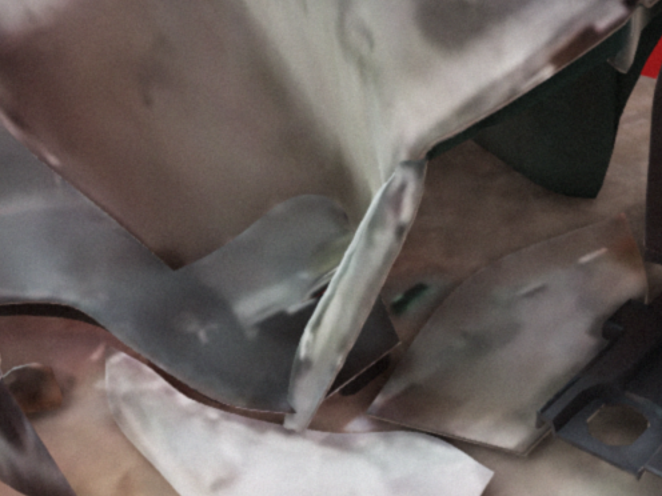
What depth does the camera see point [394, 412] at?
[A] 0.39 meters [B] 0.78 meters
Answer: [A]
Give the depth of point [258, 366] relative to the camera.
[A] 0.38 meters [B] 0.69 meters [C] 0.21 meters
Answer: [A]
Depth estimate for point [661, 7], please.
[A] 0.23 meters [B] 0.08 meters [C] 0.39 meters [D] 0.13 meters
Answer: [C]
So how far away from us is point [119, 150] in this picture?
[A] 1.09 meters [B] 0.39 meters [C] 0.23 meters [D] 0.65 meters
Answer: [B]
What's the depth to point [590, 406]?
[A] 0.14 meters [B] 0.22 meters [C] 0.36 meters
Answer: [C]
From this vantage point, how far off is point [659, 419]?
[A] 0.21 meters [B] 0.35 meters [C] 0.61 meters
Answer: [B]
